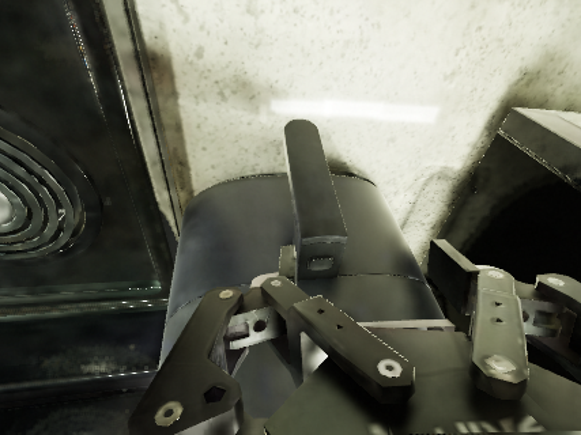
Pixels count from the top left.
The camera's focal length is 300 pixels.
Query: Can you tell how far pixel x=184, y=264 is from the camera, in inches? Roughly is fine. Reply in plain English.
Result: The distance between the lens and pixel x=184, y=264 is 11 inches.
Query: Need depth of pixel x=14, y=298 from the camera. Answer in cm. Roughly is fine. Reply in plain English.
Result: From the viewpoint of this photo, pixel x=14, y=298 is 34 centimeters away.
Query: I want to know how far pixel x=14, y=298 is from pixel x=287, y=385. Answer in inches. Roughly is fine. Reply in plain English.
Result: A string stretched from pixel x=14, y=298 to pixel x=287, y=385 would measure 14 inches.
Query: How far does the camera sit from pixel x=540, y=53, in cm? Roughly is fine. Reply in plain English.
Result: In camera coordinates, pixel x=540, y=53 has a depth of 29 centimeters.
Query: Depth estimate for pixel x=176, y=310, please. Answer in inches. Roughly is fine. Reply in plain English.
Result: The distance from the camera to pixel x=176, y=310 is 9 inches.
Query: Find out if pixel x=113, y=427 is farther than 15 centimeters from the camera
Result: yes
